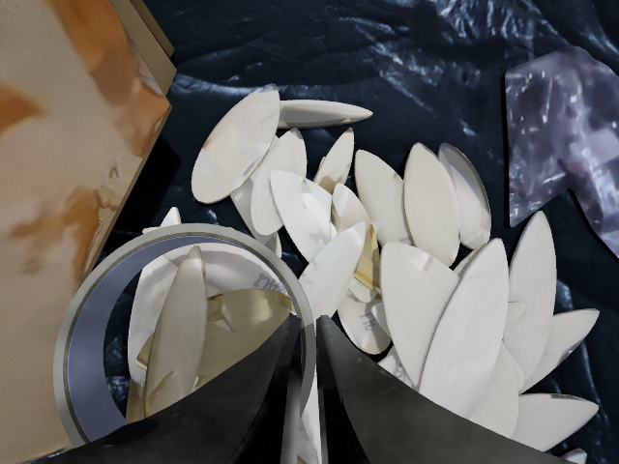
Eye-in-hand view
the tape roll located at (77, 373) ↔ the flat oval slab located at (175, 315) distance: 46 millimetres
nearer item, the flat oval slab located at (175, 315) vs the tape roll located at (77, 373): The tape roll
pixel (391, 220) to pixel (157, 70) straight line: 179 millimetres
